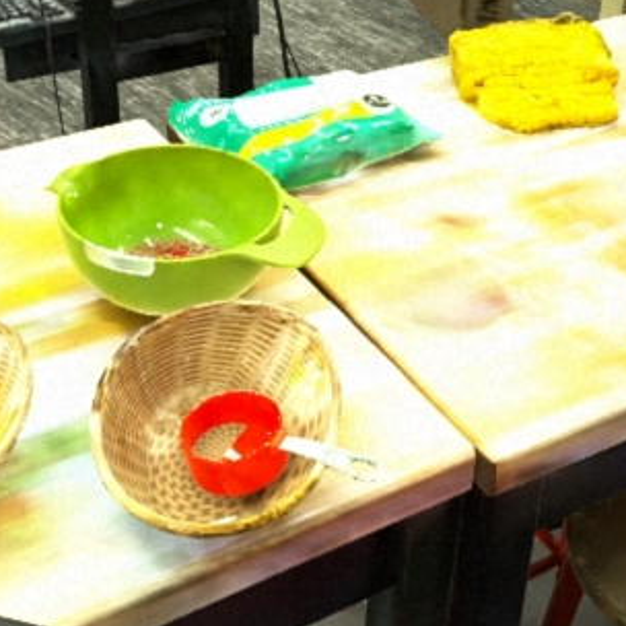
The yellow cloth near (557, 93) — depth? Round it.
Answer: 140 centimeters
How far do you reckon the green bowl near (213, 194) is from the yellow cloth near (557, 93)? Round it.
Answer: 45 centimeters
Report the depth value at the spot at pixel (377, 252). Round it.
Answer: 119 centimeters
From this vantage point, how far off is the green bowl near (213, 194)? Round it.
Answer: 117 centimeters
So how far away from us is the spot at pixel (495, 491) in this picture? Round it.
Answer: 99 centimeters
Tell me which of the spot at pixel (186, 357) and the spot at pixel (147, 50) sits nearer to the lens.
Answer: The spot at pixel (186, 357)
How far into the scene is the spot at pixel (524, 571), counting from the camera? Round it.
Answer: 109 centimeters
